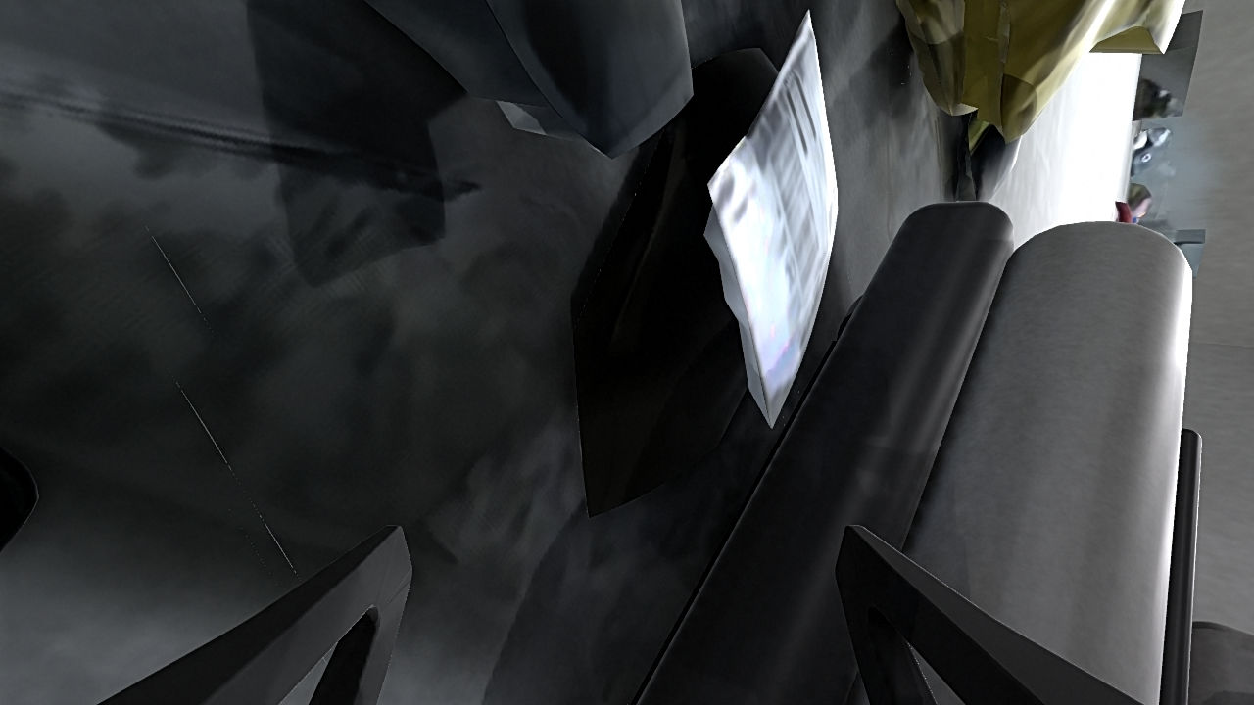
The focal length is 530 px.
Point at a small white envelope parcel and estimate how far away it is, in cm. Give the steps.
Position in the image: (773, 304)
Opposite edges: (756, 403), (782, 63)
Size in pixels = √((782 - 756)² + (403 - 63)²) = 341 px
Physical size ≈ 15.1 cm
Depth = focal length · physical size / size in pixels = 530 · 15.1 / 341 = 23.5 cm
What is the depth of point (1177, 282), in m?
0.275
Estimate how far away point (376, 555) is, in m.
0.097
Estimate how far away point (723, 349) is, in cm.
25.4
